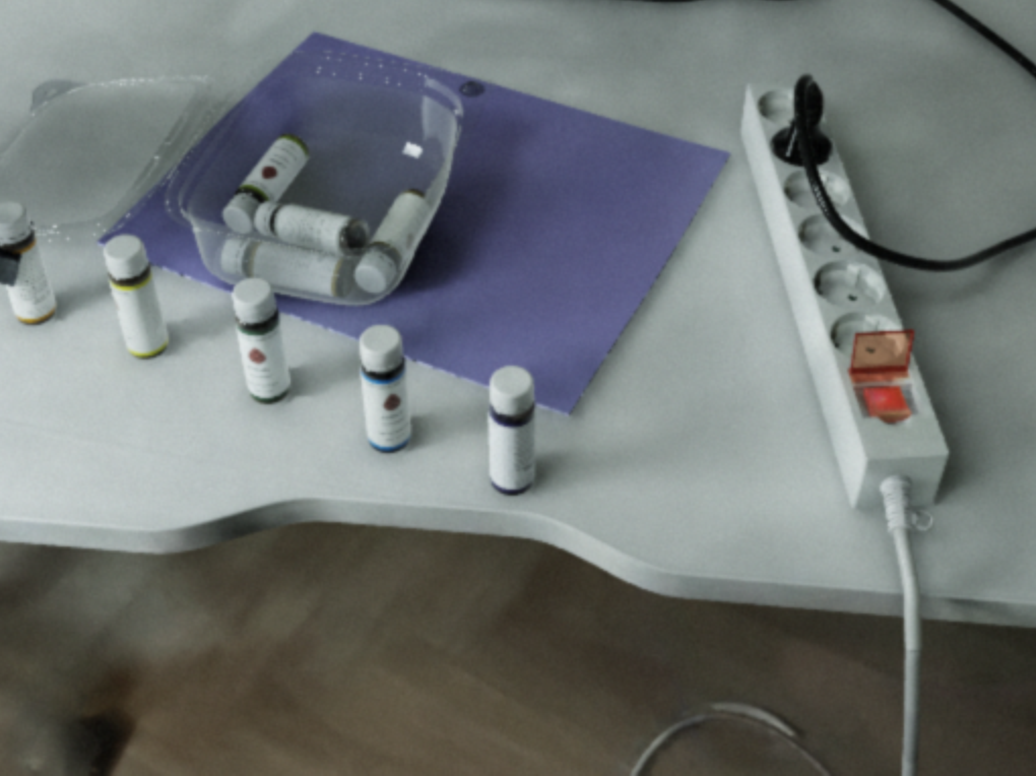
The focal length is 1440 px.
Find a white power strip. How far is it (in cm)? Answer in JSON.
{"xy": [896, 411], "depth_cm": 74.2}
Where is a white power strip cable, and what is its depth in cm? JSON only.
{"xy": [909, 584], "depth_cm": 70.3}
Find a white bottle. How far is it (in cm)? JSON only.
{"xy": [39, 301], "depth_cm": 83.4}
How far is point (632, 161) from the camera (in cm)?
95.2
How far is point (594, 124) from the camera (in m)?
0.98
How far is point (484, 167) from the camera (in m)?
0.95
